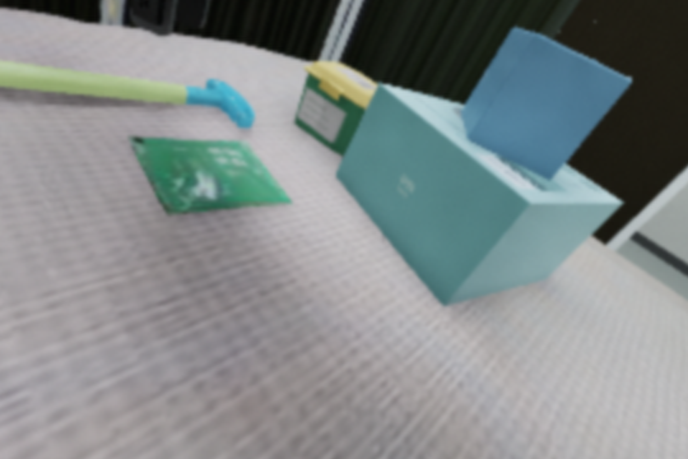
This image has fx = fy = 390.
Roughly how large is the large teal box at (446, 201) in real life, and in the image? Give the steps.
Real size ≈ 21.1 cm
Opposite edges: (349, 146), (557, 265)
Size in pixels = √((557 − 349)² + (265 − 146)²) = 240 px
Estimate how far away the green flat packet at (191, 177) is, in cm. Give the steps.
Real size ≈ 9.9 cm
Opposite edges: (145, 175), (277, 181)
Size in pixels = √((277 − 145)² + (181 − 175)²) = 132 px
Distance from the camera = focal length × real size / size in pixels = 390 × 9.9 / 132 = 29.2 cm
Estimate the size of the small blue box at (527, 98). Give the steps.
Real size ≈ 9.2 cm
Opposite edges: (484, 76), (591, 130)
Size in pixels = √((591 − 484)² + (130 − 76)²) = 120 px
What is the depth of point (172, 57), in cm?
45.5
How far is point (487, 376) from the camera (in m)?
0.239
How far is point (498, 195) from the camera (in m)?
0.242
